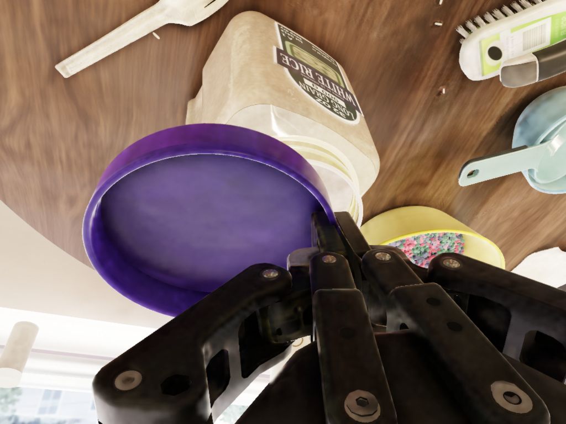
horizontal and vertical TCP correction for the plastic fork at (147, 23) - Left by 9.9 cm and up by 8.2 cm
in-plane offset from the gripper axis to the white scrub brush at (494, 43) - Right by 14.0 cm and up by 6.9 cm
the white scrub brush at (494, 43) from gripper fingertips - 21.8 cm
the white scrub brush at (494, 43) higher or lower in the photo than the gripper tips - Higher
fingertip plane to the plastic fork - 16.9 cm
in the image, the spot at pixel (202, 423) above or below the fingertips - Below
